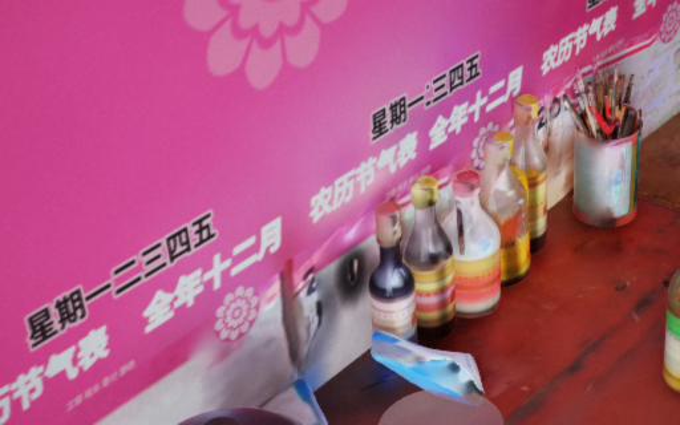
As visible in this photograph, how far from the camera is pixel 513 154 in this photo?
1.692 m

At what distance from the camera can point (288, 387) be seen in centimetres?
148.8

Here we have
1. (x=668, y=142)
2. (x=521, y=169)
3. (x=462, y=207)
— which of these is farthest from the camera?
(x=668, y=142)

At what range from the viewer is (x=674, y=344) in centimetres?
146.7

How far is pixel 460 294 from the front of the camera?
163.7 centimetres

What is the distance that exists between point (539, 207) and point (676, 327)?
342 mm

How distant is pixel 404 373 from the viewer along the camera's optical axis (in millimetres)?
1481

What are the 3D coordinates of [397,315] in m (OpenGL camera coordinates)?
(0.076, -0.135, -1.531)

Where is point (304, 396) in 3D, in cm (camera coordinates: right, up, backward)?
(-4.5, -23.3, -148.2)

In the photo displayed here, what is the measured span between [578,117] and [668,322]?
429mm

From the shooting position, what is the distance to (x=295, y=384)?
58.72 inches

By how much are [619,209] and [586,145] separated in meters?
0.122

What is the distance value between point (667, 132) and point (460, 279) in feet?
2.134

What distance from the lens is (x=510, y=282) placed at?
5.600 ft

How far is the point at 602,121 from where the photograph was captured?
1.728 m

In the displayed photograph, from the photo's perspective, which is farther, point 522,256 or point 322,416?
point 522,256

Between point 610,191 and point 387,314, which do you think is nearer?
point 387,314
